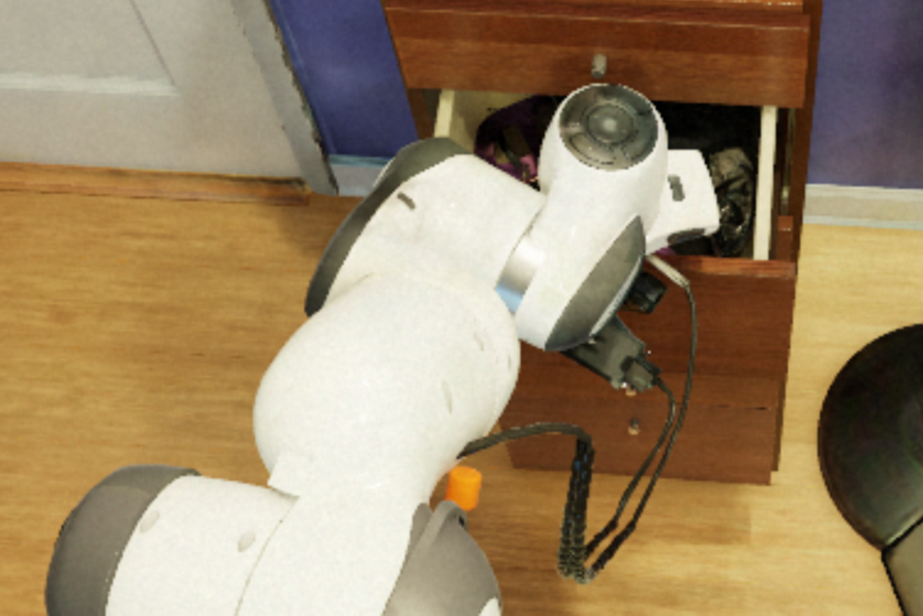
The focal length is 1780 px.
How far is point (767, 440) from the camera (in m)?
2.255
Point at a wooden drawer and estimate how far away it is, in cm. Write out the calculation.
Position in the image: (445, 33)
Edge pixels: (393, 39), (807, 61)
Size in the image = sqrt((807 - 393)**2 + (61 - 39)**2) = 415 px
Actual size ~ 34.9 cm
Distance from the camera = focal length * actual size / size in the image = 1780 * 34.9 / 415 = 149.7 cm
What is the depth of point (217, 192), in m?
2.602
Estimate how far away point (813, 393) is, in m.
2.463
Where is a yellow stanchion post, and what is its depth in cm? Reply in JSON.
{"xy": [867, 440], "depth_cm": 239.1}
